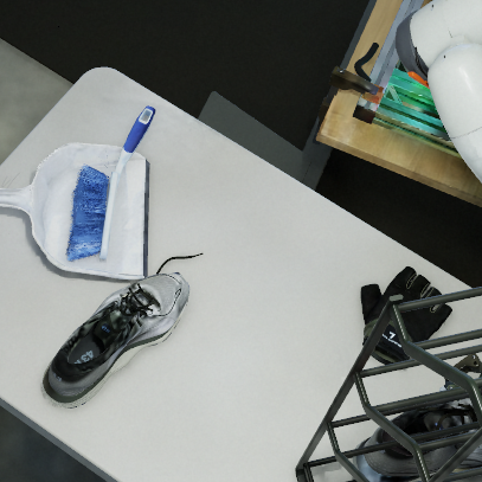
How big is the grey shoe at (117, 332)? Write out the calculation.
True size ≈ 28.9 cm
Endpoints: (43, 392), (185, 279)
Apparent size = √((185 − 43)² + (392 − 279)²) = 181 px
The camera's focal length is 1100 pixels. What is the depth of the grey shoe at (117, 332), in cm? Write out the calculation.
Distance from the camera = focal length × true size ÷ apparent size = 1100 × 28.9 ÷ 181 = 175.6 cm
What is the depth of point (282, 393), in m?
1.750
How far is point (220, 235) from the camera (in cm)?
187.4
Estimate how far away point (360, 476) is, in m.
1.362
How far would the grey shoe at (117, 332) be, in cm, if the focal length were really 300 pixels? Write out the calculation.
Distance from the camera = focal length × true size ÷ apparent size = 300 × 28.9 ÷ 181 = 47.9 cm
